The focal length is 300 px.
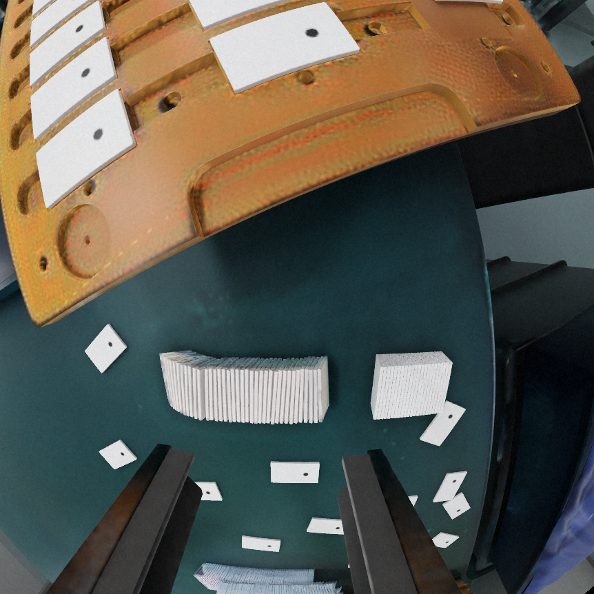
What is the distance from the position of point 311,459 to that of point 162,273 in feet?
0.536

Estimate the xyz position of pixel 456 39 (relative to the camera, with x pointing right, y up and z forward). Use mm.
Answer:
(49, 76, 56)

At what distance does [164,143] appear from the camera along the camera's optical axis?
2.43 inches

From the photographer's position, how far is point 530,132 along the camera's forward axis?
279 millimetres

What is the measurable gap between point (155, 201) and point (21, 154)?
2.46 inches

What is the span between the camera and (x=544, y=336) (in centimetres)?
29.0

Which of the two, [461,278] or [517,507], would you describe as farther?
[517,507]

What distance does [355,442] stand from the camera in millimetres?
191

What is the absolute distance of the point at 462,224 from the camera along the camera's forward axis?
168 millimetres

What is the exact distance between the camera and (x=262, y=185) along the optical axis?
6.8 cm

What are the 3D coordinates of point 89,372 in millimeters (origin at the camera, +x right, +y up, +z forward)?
(-157, -60, 183)

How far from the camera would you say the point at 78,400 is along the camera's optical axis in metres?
0.188

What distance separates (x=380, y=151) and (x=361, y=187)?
103mm

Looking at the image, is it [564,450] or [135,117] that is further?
[564,450]

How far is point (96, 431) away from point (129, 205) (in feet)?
0.740

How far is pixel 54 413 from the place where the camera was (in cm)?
19.1
